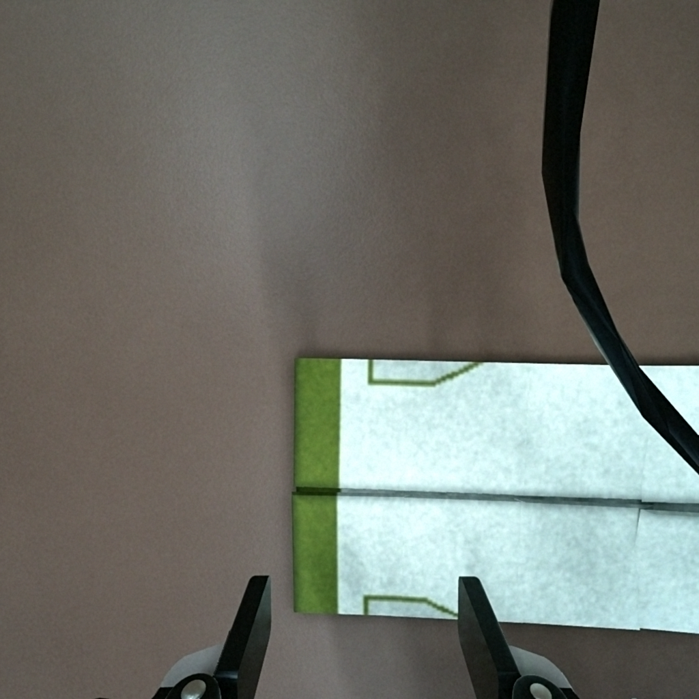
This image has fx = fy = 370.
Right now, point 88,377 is 8.0 inches from the gripper tips.
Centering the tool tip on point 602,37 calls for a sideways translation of 5.3 inches to the right.
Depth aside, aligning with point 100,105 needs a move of 5.9 inches to the left and 8.8 inches up.
